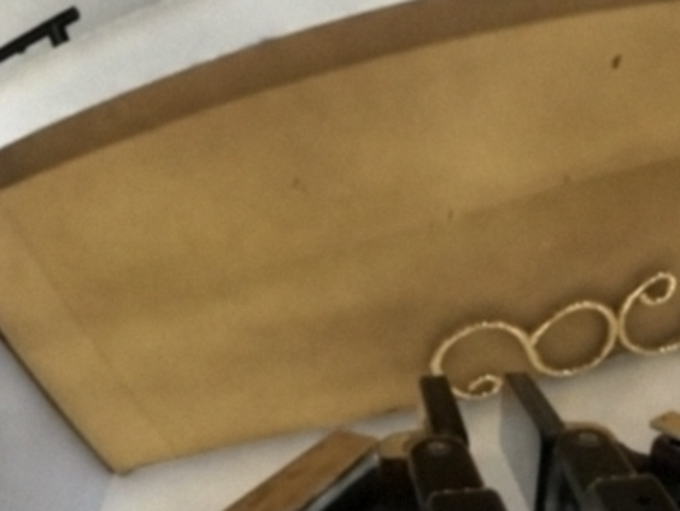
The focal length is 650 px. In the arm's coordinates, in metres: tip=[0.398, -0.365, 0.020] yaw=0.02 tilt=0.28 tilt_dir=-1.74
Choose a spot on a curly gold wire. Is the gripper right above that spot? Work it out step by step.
Curly gold wire: at (638, 286)
Where the gripper would land: (454, 300)
Gap right in the picture ~ 0.064 m
Gap up in the picture ~ 0.005 m
Picture right, in the arm's axes = (cos(yaw), sin(yaw)) = (cos(0.02), sin(0.02)) = (1.000, 0.020)
Picture up, in the arm's axes = (-sin(yaw), cos(yaw)) = (-0.020, 1.000)
Move = gap right * picture right + gap up * picture up = 0.064 * (1.000, 0.020) + 0.005 * (-0.020, 1.000) = (0.064, 0.006) m
Target = tip + move = (0.398, -0.365) + (0.064, 0.006) = (0.462, -0.359) m
Length of the move = sqrt(0.064**2 + 0.006**2) = 0.064 m
Lined up (within 0.02 m)? 0.064 >= 0.02, so no
